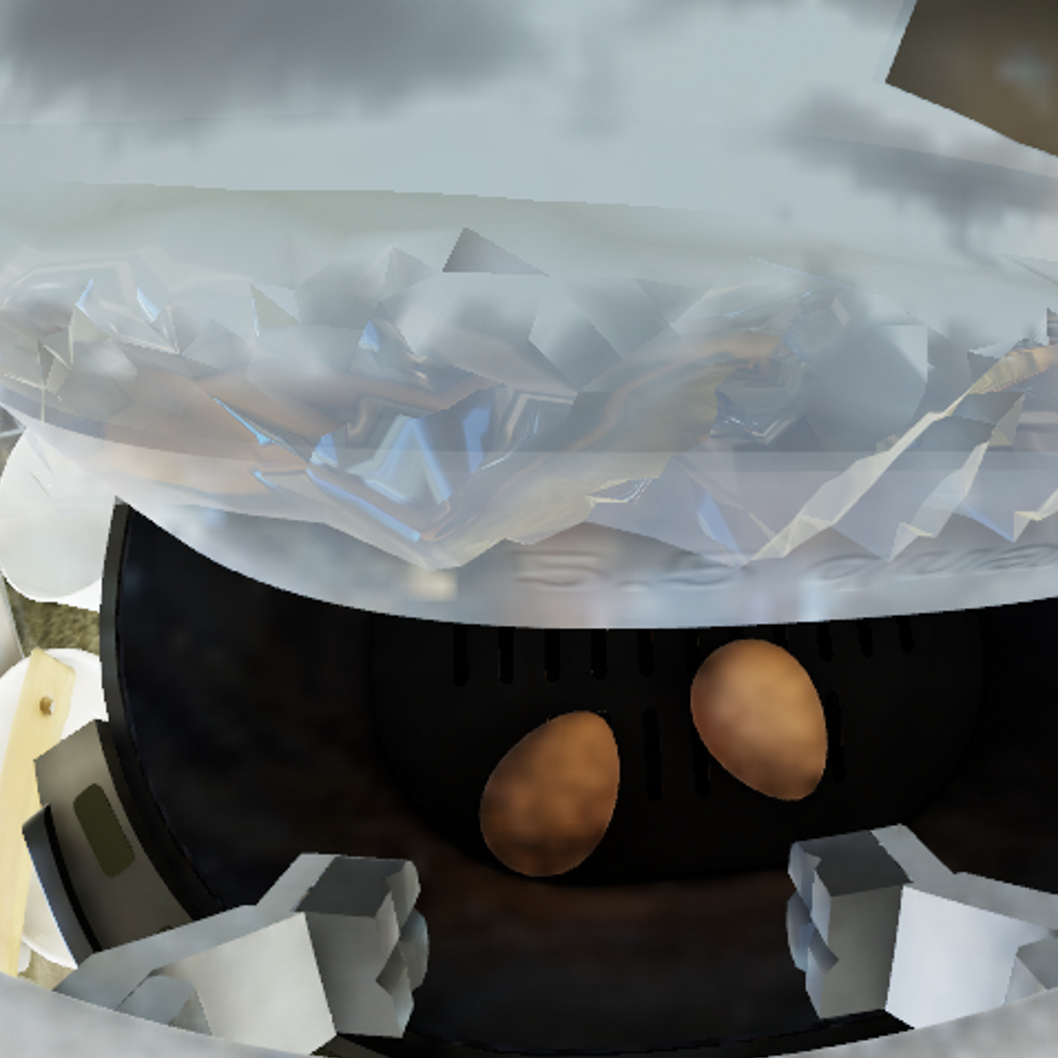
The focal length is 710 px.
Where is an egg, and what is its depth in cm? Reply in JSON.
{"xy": [541, 817], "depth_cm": 17.4}
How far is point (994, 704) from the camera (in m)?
0.211
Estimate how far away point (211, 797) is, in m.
0.110
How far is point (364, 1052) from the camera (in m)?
0.077
